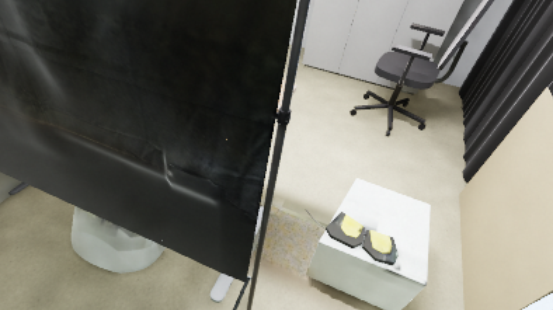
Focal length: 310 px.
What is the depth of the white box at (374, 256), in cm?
164.4
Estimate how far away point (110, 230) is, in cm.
156.7
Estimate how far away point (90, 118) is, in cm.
94.3
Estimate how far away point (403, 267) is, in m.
1.396
